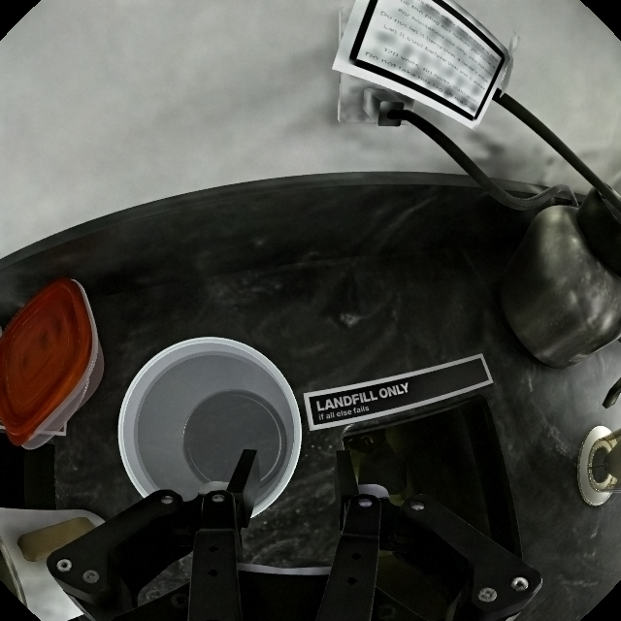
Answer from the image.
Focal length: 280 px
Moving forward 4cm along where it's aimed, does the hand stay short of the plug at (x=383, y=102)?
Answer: no
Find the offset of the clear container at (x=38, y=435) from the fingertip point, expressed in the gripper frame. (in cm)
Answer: 23.7cm to the left; 3.3cm down; 2.1cm forward
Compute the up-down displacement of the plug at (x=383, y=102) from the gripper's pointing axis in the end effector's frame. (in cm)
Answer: 21.5cm up
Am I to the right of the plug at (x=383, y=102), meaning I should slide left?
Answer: no
